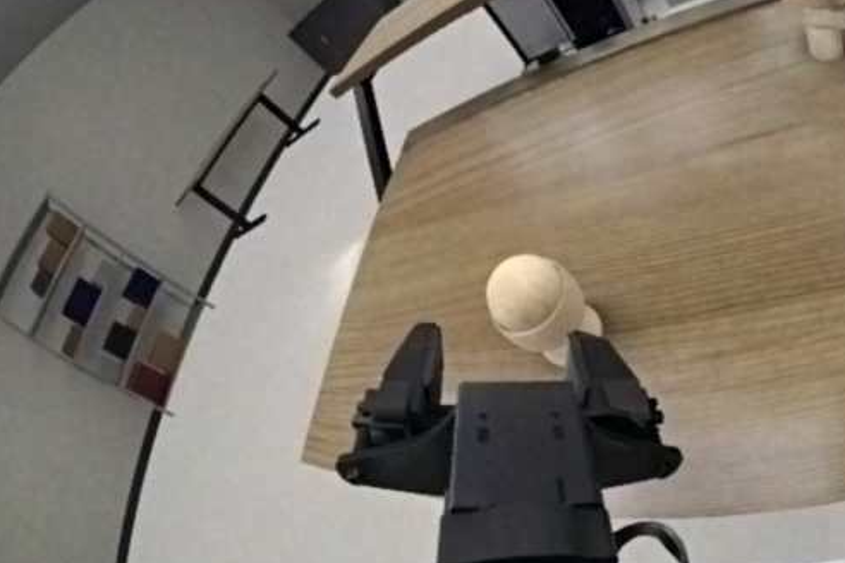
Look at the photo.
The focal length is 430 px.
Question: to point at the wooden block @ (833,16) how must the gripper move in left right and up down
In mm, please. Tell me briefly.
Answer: Adjust 247 mm to the right and 177 mm up.

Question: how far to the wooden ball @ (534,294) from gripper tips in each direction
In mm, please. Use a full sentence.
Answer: Move the gripper 17 mm to the right, 2 mm up and 39 mm forward.

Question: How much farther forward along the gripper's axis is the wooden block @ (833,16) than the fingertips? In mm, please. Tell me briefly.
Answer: 121 mm more.

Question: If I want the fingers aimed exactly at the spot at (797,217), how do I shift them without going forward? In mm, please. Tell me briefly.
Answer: I'd say 178 mm to the right and 39 mm up.

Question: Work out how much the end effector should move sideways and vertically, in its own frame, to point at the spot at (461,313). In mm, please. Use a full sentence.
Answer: It's 26 mm to the left and 76 mm down in the gripper's frame.

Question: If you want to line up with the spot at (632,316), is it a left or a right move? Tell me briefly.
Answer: Right!

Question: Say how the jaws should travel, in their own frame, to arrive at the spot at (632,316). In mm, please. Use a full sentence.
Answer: The gripper should go 81 mm to the right, 31 mm down and 67 mm forward.

